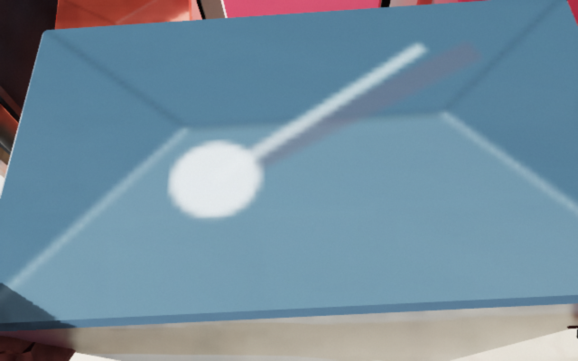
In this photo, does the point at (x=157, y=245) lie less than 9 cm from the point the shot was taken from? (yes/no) yes
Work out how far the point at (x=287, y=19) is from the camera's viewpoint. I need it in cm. 7.0 cm
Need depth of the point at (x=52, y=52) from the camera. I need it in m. 0.069 m
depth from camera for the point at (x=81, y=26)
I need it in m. 0.163 m
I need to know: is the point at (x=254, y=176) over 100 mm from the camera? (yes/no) no
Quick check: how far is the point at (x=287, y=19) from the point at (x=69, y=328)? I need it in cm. 5.2 cm
